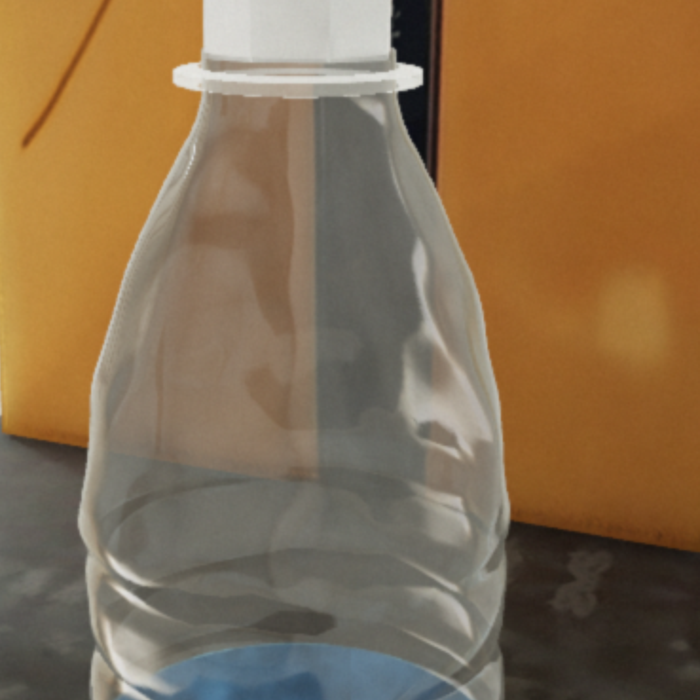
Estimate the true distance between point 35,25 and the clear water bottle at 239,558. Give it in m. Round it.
0.46 m

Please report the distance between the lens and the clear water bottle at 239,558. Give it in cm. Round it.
17 cm

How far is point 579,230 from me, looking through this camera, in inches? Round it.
20 in

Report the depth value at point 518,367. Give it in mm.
543 mm

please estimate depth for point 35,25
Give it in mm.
587 mm

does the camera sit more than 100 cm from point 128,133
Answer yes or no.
no

